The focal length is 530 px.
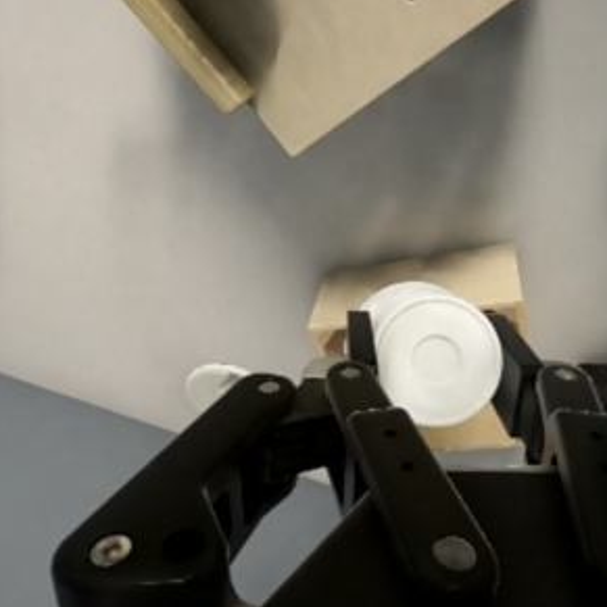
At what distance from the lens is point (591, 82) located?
26.6cm

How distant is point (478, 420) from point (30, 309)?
380mm

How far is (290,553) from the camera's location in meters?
0.488

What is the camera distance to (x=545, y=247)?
1.083ft

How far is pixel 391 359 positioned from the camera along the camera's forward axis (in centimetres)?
14.4

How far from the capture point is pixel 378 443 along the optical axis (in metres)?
0.091

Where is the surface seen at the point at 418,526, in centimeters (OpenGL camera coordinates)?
(1.7, -3.1, -7.3)

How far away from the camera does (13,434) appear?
1.649 ft

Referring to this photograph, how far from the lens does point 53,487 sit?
47.9 cm

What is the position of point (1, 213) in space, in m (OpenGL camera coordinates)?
(-0.217, 0.066, -0.418)

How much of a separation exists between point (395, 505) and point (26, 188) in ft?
1.299

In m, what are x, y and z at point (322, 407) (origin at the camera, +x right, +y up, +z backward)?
(0.005, -0.023, -0.119)

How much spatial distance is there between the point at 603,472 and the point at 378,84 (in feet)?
0.448

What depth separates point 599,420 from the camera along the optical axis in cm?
9.5

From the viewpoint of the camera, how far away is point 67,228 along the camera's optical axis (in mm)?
412
